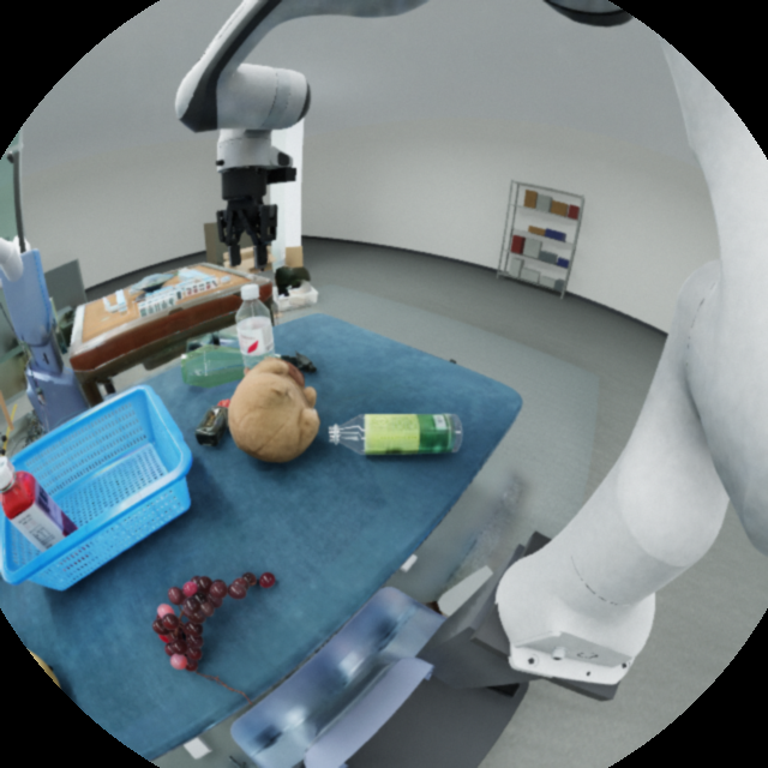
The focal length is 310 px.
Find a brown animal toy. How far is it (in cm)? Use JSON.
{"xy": [286, 413], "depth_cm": 39.9}
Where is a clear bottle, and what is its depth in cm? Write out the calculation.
Position in the image: (448, 431)
Opposite edges: (328, 434), (462, 434)
Size in the image = 462 - 328 = 134 px
Actual size ≈ 20.9 cm
Distance = focal length * actual size / size in the image = 310 * 20.9 / 134 = 48.4 cm
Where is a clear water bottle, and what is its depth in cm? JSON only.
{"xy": [259, 339], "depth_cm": 51.0}
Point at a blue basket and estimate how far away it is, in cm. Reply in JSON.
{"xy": [181, 461], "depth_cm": 30.5}
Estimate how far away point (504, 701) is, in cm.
49.7
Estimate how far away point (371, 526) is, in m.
0.38
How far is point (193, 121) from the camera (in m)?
0.21
